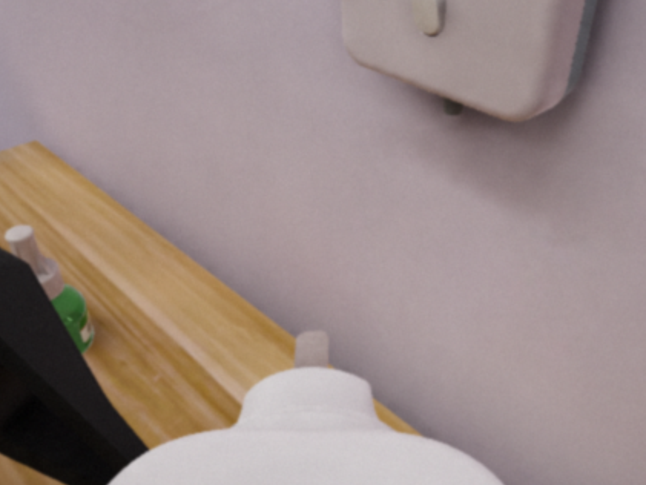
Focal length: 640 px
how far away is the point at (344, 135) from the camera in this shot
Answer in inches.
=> 12.9
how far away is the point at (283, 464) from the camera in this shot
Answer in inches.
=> 3.3
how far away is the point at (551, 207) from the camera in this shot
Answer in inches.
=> 10.2
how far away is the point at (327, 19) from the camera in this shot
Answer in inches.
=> 11.8
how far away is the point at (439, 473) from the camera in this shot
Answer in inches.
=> 3.3
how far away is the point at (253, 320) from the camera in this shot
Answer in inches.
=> 16.6
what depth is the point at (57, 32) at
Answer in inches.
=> 20.2
